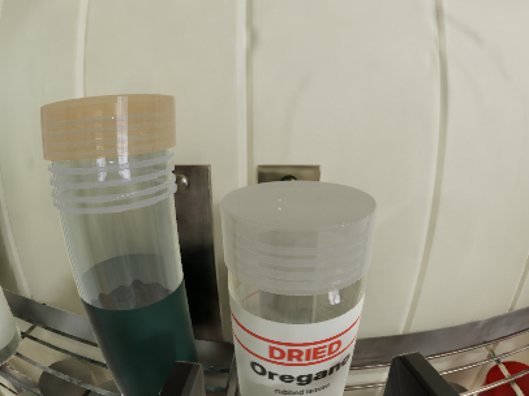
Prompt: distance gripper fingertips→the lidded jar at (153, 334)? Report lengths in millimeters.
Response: 54 mm

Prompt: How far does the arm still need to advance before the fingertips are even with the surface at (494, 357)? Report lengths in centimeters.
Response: 4.6 cm

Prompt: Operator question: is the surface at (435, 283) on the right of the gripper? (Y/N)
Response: Y

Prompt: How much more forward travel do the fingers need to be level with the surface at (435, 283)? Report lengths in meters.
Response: 0.061 m

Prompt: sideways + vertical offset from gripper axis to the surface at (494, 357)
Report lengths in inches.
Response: 5.0 in right; 2.0 in down

